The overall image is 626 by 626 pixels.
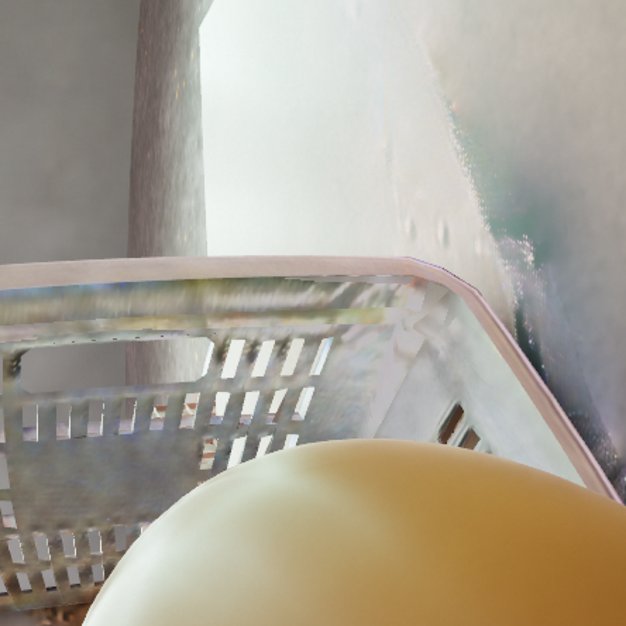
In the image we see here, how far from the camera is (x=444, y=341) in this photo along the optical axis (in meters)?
0.368

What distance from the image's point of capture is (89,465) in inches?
14.84

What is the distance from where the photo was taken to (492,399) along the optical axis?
0.332m

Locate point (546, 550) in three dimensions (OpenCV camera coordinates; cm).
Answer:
(4.4, 4.3, 12.9)

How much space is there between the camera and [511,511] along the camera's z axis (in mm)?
144

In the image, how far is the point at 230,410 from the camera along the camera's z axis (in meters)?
0.385

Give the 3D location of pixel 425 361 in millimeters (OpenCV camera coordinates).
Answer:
(58, 25, 383)

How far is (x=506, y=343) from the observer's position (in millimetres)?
335

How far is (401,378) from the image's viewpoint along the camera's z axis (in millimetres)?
398

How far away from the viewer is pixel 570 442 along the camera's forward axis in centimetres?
29.3

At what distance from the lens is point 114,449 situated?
37.5 cm

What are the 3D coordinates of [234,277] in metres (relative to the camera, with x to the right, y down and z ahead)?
(-0.034, -0.016, 0.326)

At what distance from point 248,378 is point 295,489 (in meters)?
0.212

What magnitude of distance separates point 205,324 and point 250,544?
0.653 ft

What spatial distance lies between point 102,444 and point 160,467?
0.135 ft
